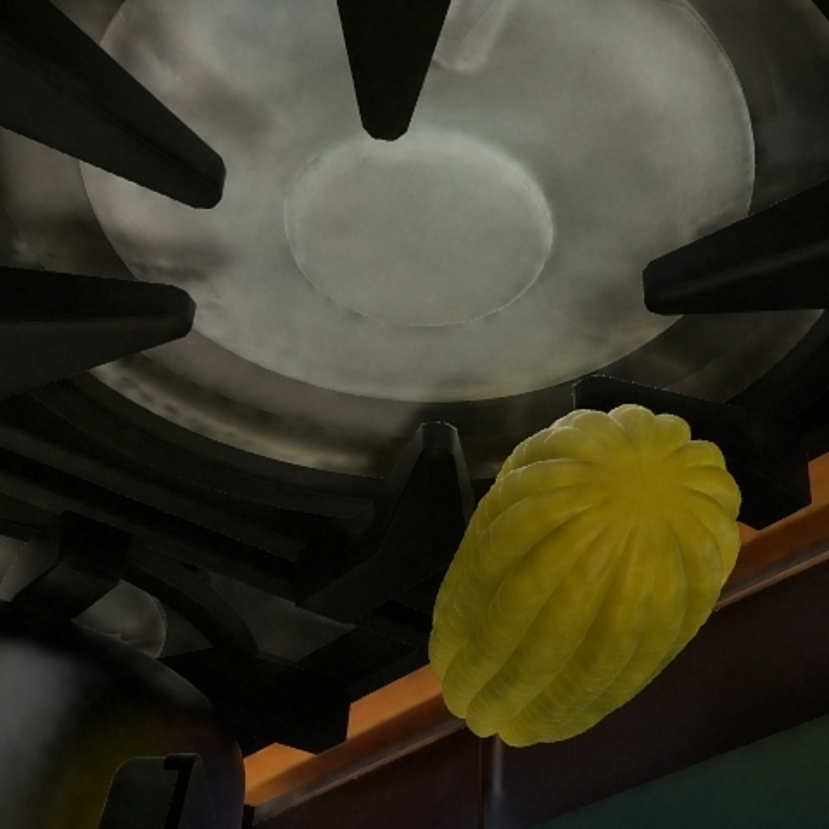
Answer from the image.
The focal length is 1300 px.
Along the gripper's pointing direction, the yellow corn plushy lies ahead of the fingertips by 1.7 centimetres.
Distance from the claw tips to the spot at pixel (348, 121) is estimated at 6.9 centimetres.
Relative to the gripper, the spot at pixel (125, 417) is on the left.
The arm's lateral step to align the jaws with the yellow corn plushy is 0.1 centimetres to the left.
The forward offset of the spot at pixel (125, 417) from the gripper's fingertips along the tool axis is 5.7 centimetres.
